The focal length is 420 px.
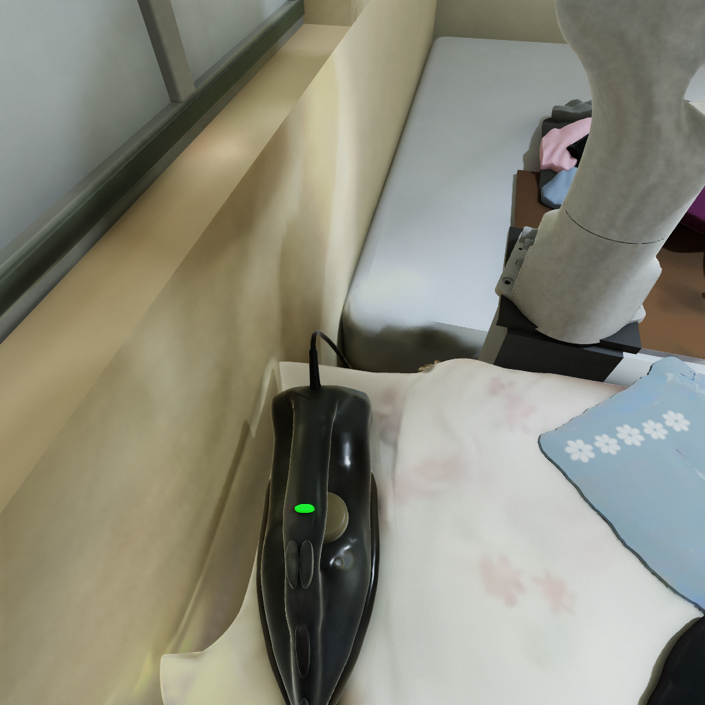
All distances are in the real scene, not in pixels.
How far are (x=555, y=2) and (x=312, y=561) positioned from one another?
1.543ft

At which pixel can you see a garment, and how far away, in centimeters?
[556,149], 115.7 centimeters

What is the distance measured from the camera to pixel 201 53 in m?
0.428

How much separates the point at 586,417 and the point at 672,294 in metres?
0.652

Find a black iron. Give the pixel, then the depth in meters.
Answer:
[309, 608], 0.302 meters

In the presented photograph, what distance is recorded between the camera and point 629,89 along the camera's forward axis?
0.328 meters

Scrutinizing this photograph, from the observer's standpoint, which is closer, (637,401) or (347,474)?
(347,474)

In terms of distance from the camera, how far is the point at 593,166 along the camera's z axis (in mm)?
397

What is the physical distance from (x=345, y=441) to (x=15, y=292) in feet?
0.949

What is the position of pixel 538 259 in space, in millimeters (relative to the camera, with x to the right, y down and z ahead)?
(222, -111, 496)

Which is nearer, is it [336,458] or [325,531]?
[325,531]

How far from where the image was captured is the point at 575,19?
0.313 m

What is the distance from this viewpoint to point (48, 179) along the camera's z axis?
28.7 centimetres

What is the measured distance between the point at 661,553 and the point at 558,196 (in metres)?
0.956

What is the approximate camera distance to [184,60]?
0.387 meters

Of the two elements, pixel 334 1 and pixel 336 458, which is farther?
pixel 334 1

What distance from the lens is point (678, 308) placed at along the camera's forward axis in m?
0.872

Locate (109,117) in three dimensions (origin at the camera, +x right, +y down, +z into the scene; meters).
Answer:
(-0.192, -0.186, 0.329)

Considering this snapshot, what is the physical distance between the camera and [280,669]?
1.079ft
